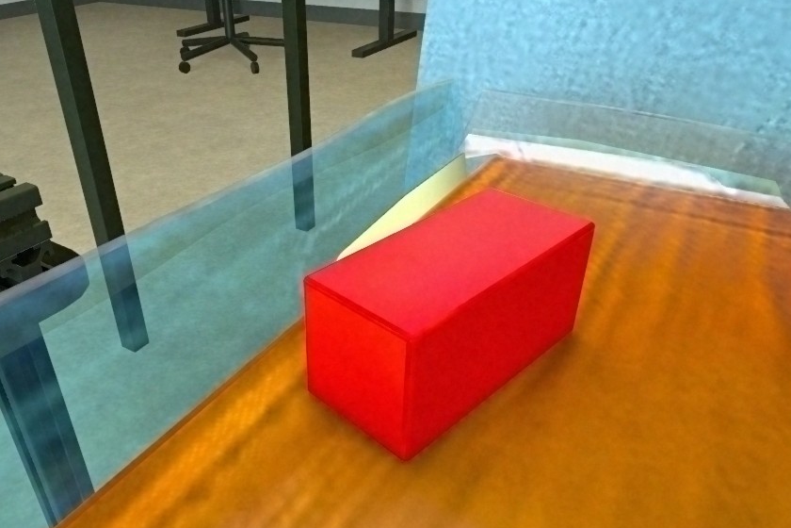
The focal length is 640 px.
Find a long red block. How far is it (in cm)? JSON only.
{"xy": [476, 291], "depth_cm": 11.6}
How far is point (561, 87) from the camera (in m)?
0.38
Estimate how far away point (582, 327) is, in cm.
15.6
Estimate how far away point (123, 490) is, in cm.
11.7
